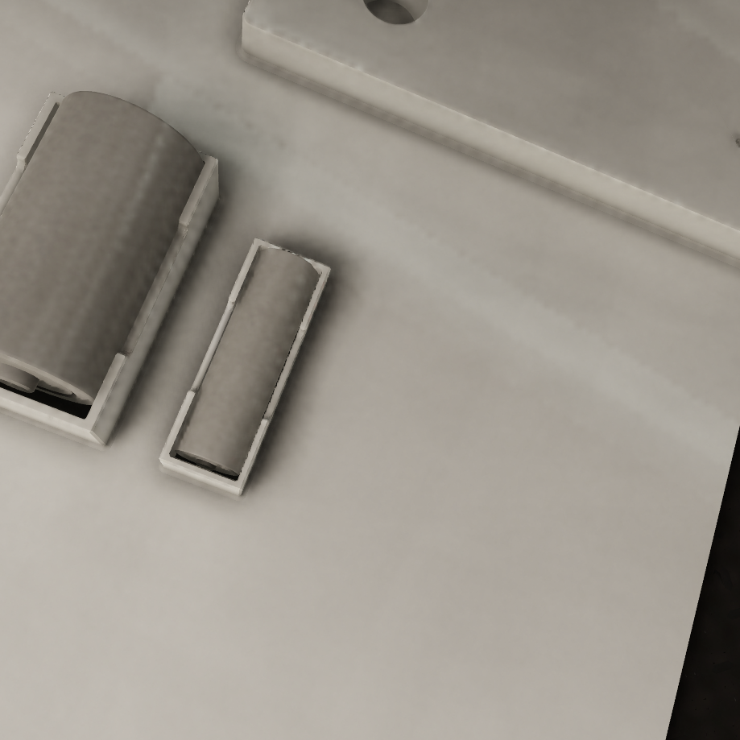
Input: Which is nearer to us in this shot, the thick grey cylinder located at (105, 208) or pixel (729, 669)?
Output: thick grey cylinder located at (105, 208)
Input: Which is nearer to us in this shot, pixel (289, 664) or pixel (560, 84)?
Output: pixel (289, 664)
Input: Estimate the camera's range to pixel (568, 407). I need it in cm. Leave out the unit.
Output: 20.8
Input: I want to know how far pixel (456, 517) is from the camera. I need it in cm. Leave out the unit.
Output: 19.7
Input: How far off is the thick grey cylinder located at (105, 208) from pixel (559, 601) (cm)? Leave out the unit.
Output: 13.2
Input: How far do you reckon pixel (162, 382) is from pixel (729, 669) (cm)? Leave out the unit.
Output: 15.3
